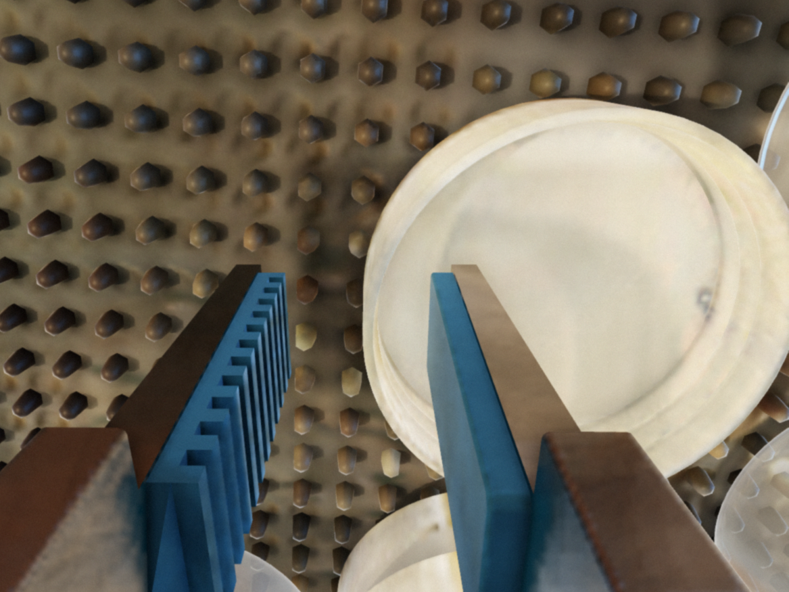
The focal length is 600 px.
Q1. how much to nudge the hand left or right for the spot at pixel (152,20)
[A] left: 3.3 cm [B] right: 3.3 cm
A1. A

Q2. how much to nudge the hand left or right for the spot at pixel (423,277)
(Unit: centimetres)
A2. right: 1.1 cm

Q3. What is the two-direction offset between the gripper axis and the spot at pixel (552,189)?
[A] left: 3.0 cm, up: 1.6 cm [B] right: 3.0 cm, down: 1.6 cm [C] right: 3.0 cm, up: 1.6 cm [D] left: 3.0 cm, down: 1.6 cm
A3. C

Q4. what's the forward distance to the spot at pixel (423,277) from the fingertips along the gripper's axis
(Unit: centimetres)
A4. 1.5 cm

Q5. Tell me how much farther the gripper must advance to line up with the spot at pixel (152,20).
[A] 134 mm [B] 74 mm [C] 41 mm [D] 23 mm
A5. D

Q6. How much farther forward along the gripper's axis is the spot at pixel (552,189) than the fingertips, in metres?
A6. 0.015 m

